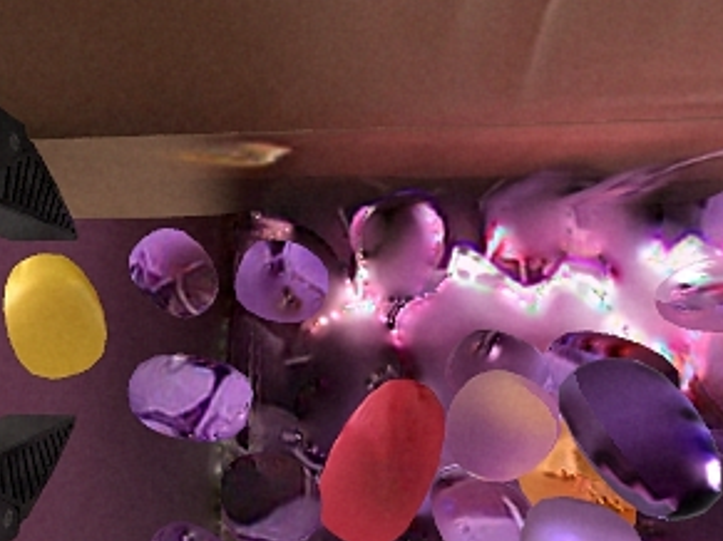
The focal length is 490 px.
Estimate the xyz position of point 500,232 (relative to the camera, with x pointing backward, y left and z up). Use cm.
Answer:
(-25.3, -5.5, 1.5)

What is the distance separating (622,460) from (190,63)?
0.589 feet

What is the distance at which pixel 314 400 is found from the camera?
210 millimetres

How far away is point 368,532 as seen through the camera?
17.5 centimetres

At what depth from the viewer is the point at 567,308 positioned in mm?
249

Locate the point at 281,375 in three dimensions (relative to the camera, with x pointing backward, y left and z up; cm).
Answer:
(-21.1, 3.9, -4.8)

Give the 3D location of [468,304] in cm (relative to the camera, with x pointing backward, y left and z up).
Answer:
(-24.2, -4.1, -1.8)

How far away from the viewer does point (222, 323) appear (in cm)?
21.2

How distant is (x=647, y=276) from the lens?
0.888 ft

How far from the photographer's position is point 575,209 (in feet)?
0.889

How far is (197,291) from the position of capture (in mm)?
189

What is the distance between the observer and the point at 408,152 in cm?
19.7

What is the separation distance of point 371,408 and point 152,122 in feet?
0.431

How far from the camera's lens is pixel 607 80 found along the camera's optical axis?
0.187 metres
